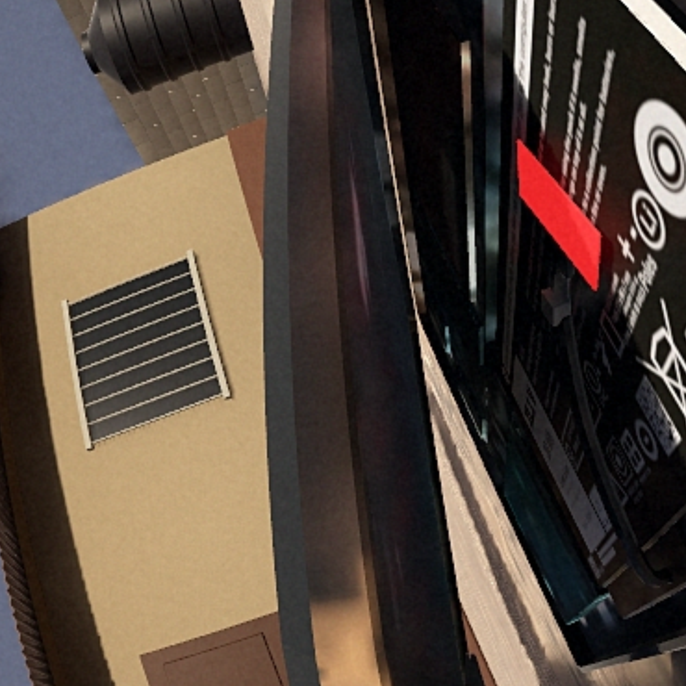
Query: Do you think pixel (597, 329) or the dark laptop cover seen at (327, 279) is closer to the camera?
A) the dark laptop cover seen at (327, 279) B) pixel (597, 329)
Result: A
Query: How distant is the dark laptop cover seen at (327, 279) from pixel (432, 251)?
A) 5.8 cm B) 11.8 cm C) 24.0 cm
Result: C
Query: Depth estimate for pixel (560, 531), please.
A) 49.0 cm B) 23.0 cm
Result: B
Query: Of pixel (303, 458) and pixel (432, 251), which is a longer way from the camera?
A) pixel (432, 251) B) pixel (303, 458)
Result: A
